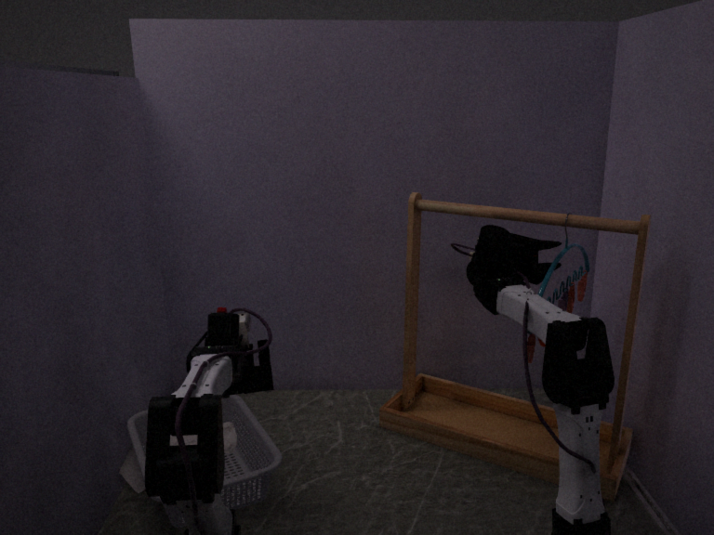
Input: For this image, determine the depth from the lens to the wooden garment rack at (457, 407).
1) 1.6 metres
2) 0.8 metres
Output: 1
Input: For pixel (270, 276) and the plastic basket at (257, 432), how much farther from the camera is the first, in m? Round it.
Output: 0.3 metres
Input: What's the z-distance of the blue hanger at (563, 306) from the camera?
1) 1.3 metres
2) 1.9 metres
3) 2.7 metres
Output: 1
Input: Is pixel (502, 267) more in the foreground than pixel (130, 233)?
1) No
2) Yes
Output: 2
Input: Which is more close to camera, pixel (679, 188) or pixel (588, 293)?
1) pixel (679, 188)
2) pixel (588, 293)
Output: 1
